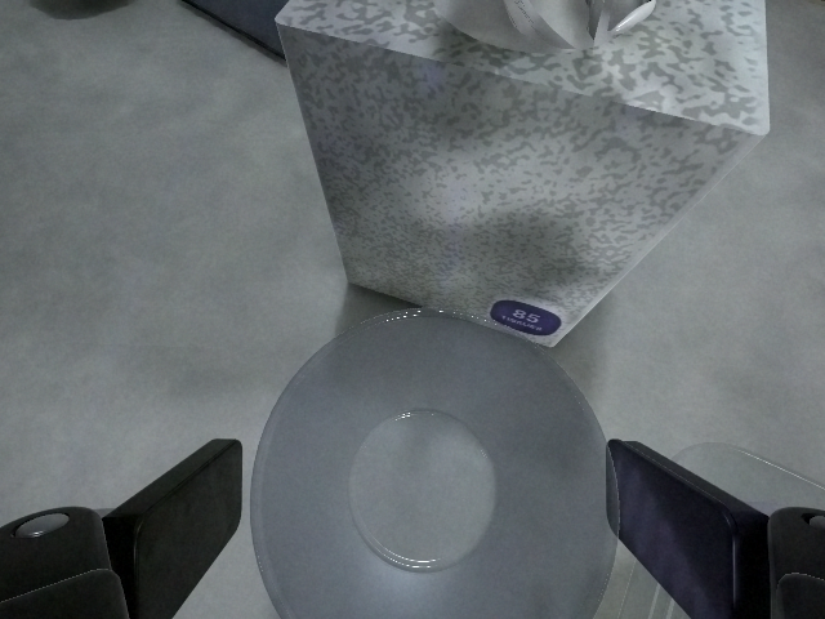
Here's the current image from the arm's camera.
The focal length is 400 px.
side-to-side offset of the spot at pixel (18, 83) from fingertips
(a) left 28 cm
(b) right 28 cm
-> a
How far is the spot at pixel (105, 304) from where the picture was taken?
(a) 54 cm
(b) 33 cm
(c) 21 cm
-> c
tcp to the spot at pixel (18, 83) along the approach axis, how far
(a) 17 cm
(b) 63 cm
(c) 33 cm
(d) 120 cm
-> a
What left-right shift would put the TCP in line with the spot at pixel (105, 304)?
(a) right 16 cm
(b) left 16 cm
-> b
